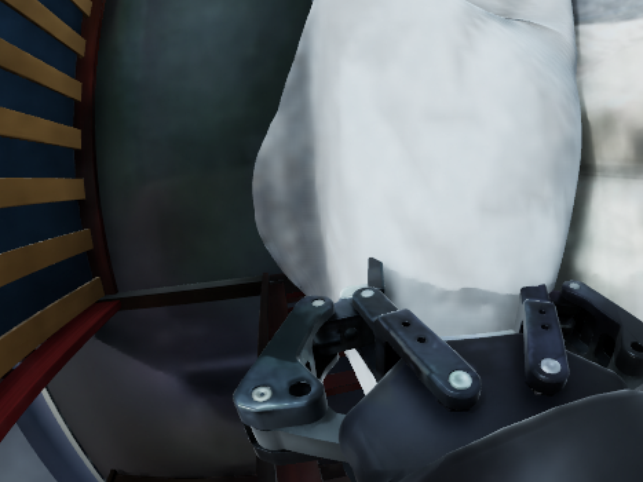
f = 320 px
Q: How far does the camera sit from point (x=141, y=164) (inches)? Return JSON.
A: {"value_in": 35.6}
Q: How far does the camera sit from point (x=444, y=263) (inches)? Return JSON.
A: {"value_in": 4.8}
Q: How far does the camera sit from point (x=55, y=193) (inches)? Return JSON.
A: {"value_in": 25.4}
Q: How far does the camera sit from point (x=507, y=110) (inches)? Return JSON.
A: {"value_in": 3.9}
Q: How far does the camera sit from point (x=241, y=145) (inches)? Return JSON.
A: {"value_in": 37.2}
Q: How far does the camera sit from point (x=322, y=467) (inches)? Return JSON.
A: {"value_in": 45.3}
